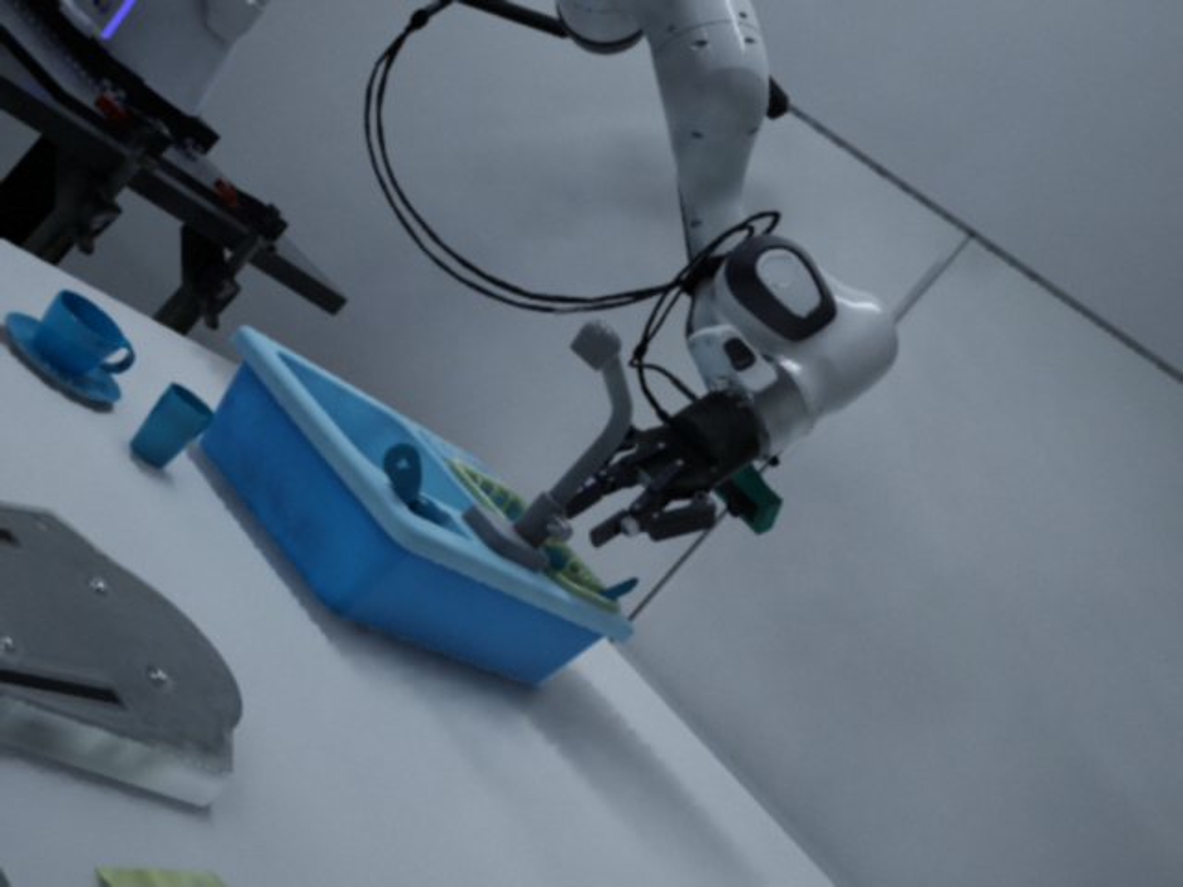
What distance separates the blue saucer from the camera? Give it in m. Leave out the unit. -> 1.014
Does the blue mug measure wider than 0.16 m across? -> no
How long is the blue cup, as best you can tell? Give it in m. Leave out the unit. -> 0.063
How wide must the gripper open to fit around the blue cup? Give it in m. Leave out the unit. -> 0.036
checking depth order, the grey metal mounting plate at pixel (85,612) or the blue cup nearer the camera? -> grey metal mounting plate
